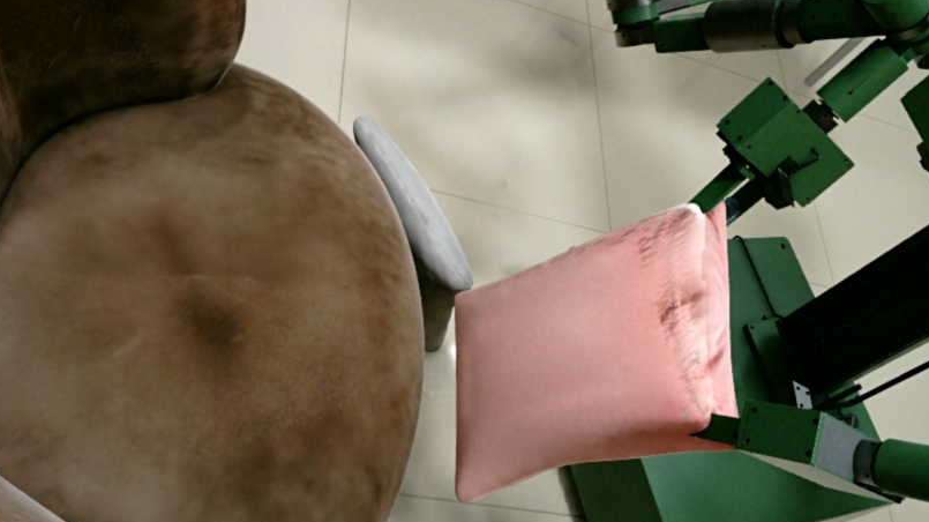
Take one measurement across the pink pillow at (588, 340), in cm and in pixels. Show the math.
Real size: about 23.8 cm
Endpoints: (571, 249), (611, 460)
Apparent size = sqrt((611 - 571)^2 + (460 - 249)^2) = 215 px
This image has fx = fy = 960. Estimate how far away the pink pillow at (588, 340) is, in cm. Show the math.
Depth = focal length * real size / apparent size = 960 * 23.8 / 215 = 106.3 cm
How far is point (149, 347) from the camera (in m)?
1.044
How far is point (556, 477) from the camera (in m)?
1.652
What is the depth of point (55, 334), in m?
1.016
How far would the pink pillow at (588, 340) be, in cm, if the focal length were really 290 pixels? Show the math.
Depth = focal length * real size / apparent size = 290 * 23.8 / 215 = 32.1 cm
